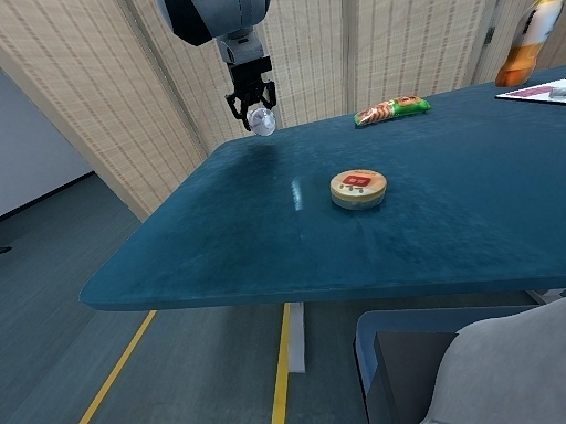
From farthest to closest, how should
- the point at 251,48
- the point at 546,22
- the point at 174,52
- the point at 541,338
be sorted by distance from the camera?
the point at 174,52 > the point at 546,22 > the point at 251,48 > the point at 541,338

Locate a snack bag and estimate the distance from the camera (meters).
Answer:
(368,115), 0.522 meters

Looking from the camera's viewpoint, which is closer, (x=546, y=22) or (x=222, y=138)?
(x=546, y=22)

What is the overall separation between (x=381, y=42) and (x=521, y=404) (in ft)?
3.669

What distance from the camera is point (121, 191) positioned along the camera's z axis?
71.7cm

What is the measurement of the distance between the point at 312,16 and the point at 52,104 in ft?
3.054

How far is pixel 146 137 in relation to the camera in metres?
0.792

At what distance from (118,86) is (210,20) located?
2.306 feet

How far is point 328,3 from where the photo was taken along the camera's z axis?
2.323ft

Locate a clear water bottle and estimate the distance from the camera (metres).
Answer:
(258, 115), 0.459 metres

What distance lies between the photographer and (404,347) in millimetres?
111

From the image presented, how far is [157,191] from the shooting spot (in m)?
0.843

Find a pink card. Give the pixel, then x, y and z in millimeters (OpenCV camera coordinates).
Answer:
(541, 89), at (627, -297, 436)

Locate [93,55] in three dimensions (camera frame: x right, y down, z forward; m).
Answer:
(-0.671, -0.553, 0.635)

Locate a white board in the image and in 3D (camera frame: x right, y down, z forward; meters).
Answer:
[555,99], at (0.577, -0.238, 0.380)

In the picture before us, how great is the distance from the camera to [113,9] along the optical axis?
0.692 metres

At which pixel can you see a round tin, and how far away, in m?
(365, 204), 0.246 m

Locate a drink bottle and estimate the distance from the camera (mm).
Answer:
[534,34], 453 mm

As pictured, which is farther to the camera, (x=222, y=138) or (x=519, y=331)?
(x=222, y=138)

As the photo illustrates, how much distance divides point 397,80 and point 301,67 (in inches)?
17.63

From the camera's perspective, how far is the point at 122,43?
714mm

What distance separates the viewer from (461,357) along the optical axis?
0.091 meters

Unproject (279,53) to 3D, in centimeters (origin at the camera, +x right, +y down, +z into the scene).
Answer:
(-1.4, -58.7, 66.5)
